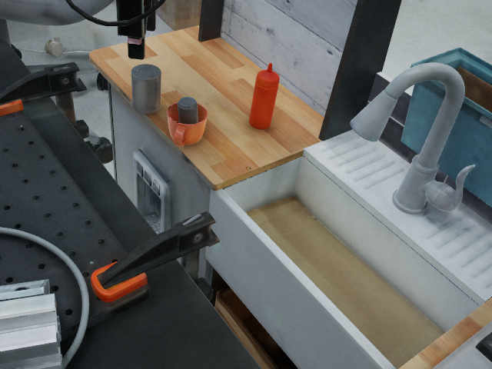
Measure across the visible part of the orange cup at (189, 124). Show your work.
Physical size ≈ 5.2 cm
Endpoints: (168, 124), (205, 124)
Apparent size = 205 - 168 = 37 px
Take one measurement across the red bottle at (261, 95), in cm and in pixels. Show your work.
Physical size ≈ 3.4 cm
Endpoints: (253, 93), (275, 98)
Apparent size = √((275 - 253)² + (98 - 93)²) = 23 px
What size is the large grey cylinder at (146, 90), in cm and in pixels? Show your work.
Physical size ≈ 7.4 cm
Endpoints: (146, 63), (146, 113)
Apparent size = 113 - 63 = 50 px
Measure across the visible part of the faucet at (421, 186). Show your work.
Physical size ≈ 5.1 cm
Endpoints: (404, 177), (437, 196)
Apparent size = √((437 - 404)² + (196 - 177)²) = 38 px
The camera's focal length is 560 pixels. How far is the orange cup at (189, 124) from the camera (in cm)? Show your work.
Distance from the camera = focal length × physical size / apparent size = 560 × 5.2 / 37 = 78.7 cm
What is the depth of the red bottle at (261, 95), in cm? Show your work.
Distance from the camera = focal length × physical size / apparent size = 560 × 3.4 / 23 = 82.8 cm
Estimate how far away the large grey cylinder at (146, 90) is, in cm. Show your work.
Distance from the camera = focal length × physical size / apparent size = 560 × 7.4 / 50 = 82.9 cm
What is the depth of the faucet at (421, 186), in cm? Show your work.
Distance from the camera = focal length × physical size / apparent size = 560 × 5.1 / 38 = 75.2 cm
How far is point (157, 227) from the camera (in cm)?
102.1
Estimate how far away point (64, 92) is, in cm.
59.9
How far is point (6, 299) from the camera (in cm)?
36.8
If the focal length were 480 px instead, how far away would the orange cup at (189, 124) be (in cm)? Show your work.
Distance from the camera = focal length × physical size / apparent size = 480 × 5.2 / 37 = 67.5 cm
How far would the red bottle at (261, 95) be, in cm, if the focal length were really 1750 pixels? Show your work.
Distance from the camera = focal length × physical size / apparent size = 1750 × 3.4 / 23 = 258.7 cm
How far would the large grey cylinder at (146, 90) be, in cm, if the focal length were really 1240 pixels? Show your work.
Distance from the camera = focal length × physical size / apparent size = 1240 × 7.4 / 50 = 183.5 cm
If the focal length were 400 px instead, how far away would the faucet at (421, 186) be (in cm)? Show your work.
Distance from the camera = focal length × physical size / apparent size = 400 × 5.1 / 38 = 53.7 cm
